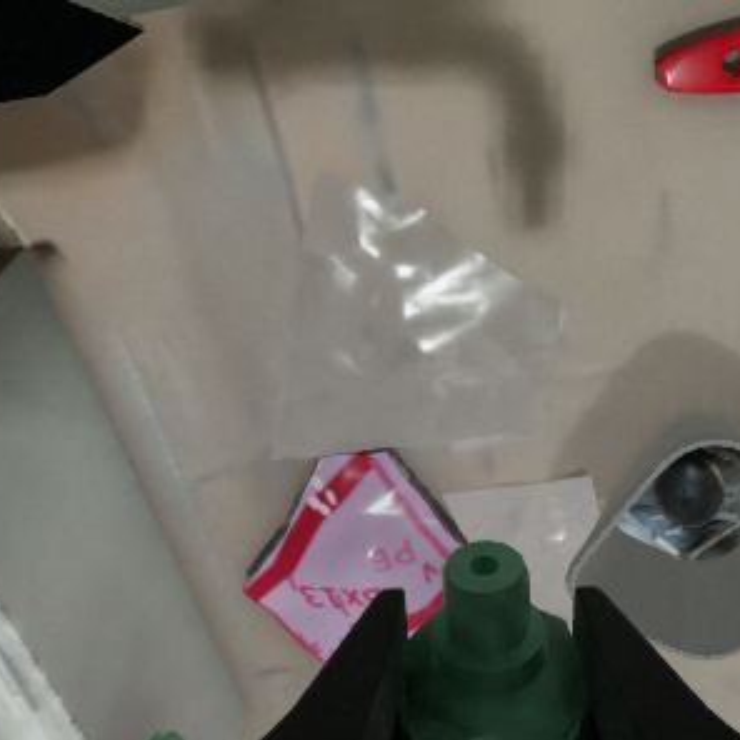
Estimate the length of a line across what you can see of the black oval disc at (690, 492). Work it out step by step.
True span ≈ 2.7 cm
Endpoints: (665, 518), (716, 467)
Apparent span = √((716 − 665)² + (518 − 467)²) = 72 px
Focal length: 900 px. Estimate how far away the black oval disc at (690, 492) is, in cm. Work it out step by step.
Depth = focal length × true span / apparent span = 900 × 2.7 / 72 = 33.8 cm
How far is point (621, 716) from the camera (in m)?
0.082
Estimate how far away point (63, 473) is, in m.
0.301
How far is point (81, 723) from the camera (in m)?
0.288
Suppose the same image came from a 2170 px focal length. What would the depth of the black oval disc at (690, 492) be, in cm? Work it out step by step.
Depth = focal length × true span / apparent span = 2170 × 2.7 / 72 = 81.4 cm
